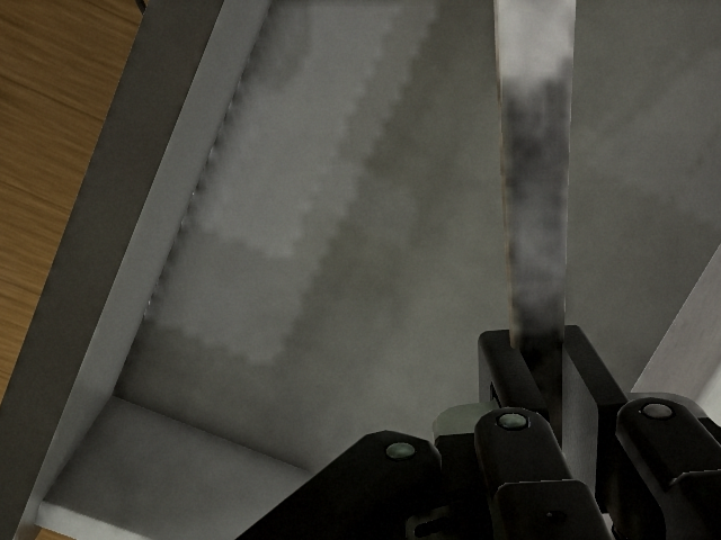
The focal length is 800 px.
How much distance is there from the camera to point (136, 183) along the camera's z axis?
0.239 metres

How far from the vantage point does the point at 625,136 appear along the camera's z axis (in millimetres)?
356

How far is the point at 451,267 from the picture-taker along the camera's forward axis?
374 mm

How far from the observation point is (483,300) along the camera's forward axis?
1.243 ft

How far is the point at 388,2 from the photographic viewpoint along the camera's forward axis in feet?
1.111

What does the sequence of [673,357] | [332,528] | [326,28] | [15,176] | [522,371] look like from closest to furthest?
[332,528]
[522,371]
[673,357]
[326,28]
[15,176]

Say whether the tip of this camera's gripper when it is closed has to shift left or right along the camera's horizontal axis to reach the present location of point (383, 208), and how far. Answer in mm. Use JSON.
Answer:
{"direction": "left", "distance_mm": 25}

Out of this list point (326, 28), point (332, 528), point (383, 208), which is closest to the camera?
point (332, 528)

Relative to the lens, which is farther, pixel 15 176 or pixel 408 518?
pixel 15 176

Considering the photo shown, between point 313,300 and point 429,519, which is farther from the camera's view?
point 313,300

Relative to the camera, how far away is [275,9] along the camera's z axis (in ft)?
1.113

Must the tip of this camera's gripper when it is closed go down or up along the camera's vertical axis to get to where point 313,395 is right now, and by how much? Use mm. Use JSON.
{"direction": "down", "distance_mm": 41}

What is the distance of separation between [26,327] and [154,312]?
35.39 inches

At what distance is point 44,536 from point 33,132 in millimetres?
646

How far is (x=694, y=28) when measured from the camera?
1.123 ft

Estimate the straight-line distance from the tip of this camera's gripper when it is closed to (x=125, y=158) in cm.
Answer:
13.6

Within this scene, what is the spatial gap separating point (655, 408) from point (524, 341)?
3.5 centimetres

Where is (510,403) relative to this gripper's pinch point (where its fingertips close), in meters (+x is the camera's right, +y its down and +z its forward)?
(-0.010, 0.001, -0.034)

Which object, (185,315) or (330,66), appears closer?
(330,66)

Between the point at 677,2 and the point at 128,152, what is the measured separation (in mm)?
243

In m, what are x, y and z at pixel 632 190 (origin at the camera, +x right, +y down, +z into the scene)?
(0.125, -0.037, 0.363)

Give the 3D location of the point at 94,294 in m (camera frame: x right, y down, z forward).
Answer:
(-0.082, 0.007, 0.249)

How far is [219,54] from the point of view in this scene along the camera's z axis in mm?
258

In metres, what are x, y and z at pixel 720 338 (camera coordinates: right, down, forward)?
(0.102, 0.019, 0.222)

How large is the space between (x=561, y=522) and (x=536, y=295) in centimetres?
6.6

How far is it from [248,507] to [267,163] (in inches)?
6.06

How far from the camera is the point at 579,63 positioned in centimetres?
34.6
